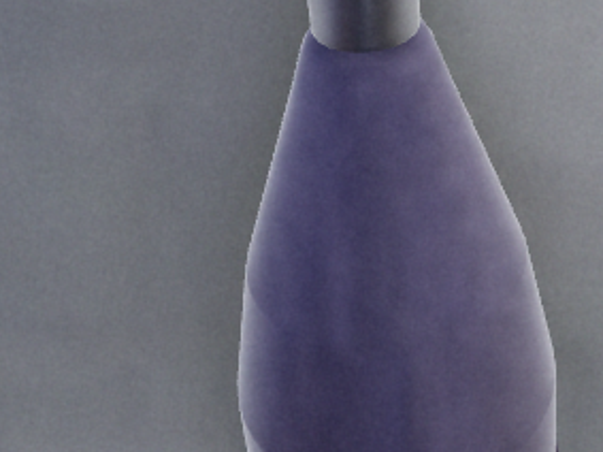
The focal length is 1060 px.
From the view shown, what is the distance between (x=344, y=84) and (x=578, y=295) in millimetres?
36

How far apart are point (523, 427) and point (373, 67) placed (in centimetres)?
2.5

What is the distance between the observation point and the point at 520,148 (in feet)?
0.240

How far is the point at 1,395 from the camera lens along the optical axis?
0.093 m

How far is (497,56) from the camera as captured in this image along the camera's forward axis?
6.9 centimetres

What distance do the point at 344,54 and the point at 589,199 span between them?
0.098 ft

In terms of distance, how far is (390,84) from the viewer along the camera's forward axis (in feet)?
0.175

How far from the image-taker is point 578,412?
9.0 cm

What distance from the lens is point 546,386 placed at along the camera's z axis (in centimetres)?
6.6

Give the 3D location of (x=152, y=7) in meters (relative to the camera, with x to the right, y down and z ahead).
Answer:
(-0.009, -0.014, 0.068)

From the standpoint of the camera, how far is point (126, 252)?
0.082m

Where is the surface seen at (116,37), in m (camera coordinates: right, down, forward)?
(-0.012, -0.012, 0.070)

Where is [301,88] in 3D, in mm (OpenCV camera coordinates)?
(0, -7, 56)

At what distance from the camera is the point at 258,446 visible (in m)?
0.068

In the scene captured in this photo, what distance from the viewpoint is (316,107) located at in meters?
0.055
